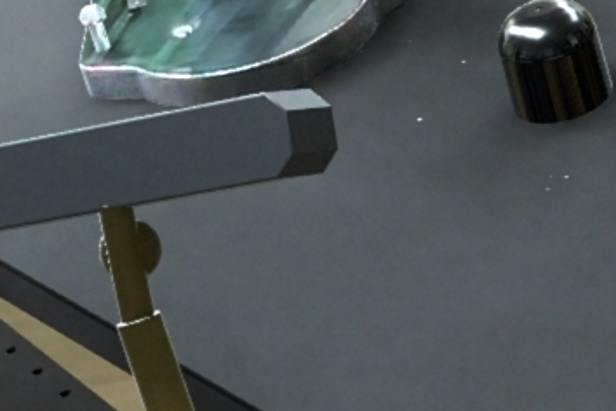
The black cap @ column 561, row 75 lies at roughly 1.7 meters from the camera.
